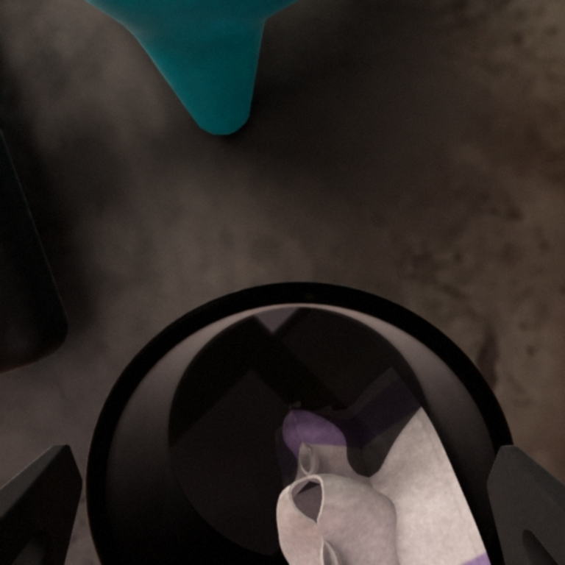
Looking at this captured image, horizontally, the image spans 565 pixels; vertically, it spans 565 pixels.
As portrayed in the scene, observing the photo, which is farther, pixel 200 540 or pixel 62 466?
pixel 200 540

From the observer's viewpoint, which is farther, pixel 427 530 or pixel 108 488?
pixel 427 530

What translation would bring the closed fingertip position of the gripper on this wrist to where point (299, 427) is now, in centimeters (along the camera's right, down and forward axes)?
(1.2, 6.6, 23.8)

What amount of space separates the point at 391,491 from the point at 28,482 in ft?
0.958

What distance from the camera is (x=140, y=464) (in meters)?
0.312

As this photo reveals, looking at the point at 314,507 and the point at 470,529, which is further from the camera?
the point at 314,507

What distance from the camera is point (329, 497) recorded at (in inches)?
11.19

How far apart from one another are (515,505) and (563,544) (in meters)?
0.015

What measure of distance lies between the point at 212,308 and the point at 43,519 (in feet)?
0.567

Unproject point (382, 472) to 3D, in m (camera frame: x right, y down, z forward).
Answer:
(0.075, 0.143, 0.351)

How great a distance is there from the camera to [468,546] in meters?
0.278

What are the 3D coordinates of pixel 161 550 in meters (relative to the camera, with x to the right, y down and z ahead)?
(-0.080, 0.177, 0.309)

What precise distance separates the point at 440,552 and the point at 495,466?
0.236 meters

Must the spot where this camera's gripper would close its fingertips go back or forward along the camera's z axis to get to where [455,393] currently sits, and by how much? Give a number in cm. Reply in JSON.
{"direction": "forward", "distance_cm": 18.2}

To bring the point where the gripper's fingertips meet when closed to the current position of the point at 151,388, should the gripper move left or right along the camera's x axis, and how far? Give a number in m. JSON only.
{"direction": "left", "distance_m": 0.083}

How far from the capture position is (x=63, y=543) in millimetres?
94

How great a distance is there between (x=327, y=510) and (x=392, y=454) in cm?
8.7

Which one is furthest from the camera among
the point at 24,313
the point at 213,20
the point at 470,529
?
the point at 24,313

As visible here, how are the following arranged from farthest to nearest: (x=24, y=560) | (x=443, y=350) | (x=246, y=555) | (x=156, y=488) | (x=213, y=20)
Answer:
(x=246, y=555) > (x=156, y=488) > (x=443, y=350) > (x=213, y=20) > (x=24, y=560)

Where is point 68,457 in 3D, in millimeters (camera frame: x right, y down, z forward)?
(-44, 36, 96)

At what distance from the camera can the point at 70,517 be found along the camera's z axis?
97 millimetres

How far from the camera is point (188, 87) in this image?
30.1 cm

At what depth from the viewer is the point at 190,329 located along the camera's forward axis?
25.8cm

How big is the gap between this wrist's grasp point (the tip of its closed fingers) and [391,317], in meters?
0.166

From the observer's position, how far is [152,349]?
0.259 m

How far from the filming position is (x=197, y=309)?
258mm

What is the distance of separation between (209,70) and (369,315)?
0.174m
